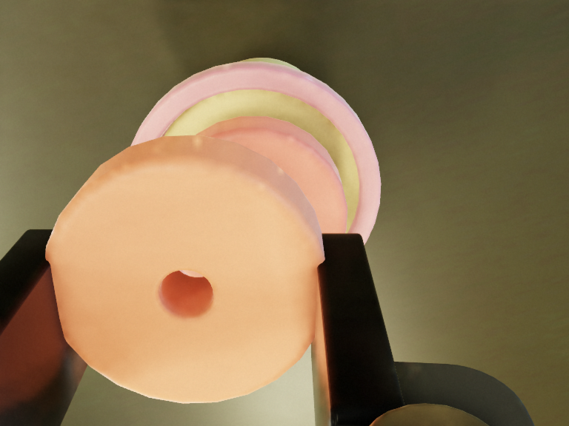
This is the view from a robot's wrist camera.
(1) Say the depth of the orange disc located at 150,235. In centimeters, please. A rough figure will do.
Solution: 8 centimeters
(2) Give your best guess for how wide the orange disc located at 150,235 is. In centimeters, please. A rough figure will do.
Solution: 4 centimeters
